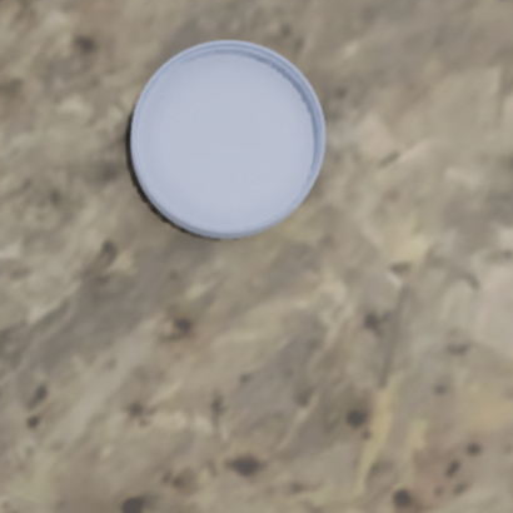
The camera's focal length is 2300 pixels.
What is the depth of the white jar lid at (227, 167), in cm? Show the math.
Physical size ≈ 7.2 cm
Edge pixels: (227, 40), (227, 238)
Size in pixels = 238 − 40 = 198 px
Depth = focal length × physical size ÷ size in pixels = 2300 × 7.2 ÷ 198 = 83.6 cm
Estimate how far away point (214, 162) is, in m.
0.81
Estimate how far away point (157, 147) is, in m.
0.81
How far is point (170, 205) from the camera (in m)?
0.81
